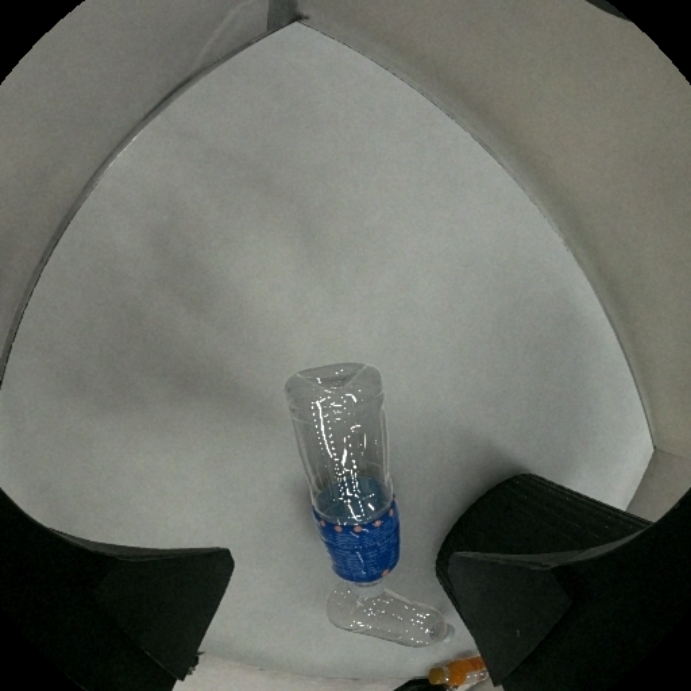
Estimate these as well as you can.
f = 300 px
Question: From the viewpoint of this shot, is the unlabeled clear plastic bottle at (x=388, y=610) under 33 centimetres away?
a: Yes
b: No
Answer: a

Question: Tell me the distance from the viewpoint to the orange plastic bottle at (x=456, y=664).
a: 30 centimetres
b: 18 centimetres
c: 49 centimetres
Answer: a

Question: Next: depth of the point at (x=578, y=425) minus depth of the point at (x=464, y=435).
a: 3 centimetres
b: 5 centimetres
Answer: b

Question: How distant is the point at (x=578, y=425) from the unlabeled clear plastic bottle at (x=388, y=610)?
a: 33 centimetres
b: 16 centimetres
Answer: a

Question: Compute the depth of the point at (x=327, y=288) in camera coordinates.
a: 22 centimetres
b: 11 centimetres
c: 5 centimetres
d: 45 centimetres
Answer: a

Question: Next, the distance between the point at (x=464, y=435) and the orange plastic bottle at (x=456, y=664).
a: 53 centimetres
b: 114 centimetres
c: 25 centimetres
Answer: a

Question: At what distance from the camera does the point at (x=304, y=486) appear?
a: 33 centimetres
b: 16 centimetres
c: 23 centimetres
Answer: c

Question: Estimate, in the real 3D scene, the distance from the point at (x=327, y=288) to the point at (x=99, y=491).
a: 57 centimetres
b: 28 centimetres
Answer: b

